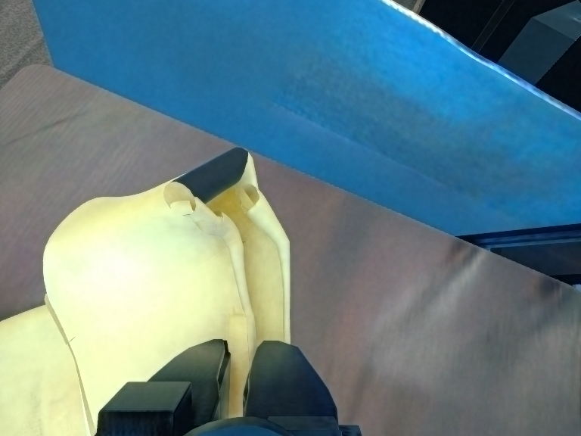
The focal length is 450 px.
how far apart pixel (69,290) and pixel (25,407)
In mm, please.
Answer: 110 mm
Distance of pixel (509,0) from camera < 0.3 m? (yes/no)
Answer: No
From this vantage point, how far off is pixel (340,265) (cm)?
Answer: 29.1 cm
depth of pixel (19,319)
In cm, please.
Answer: 22.0 cm
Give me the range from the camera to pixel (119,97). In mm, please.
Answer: 320 mm
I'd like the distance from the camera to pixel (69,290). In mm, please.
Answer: 141 mm
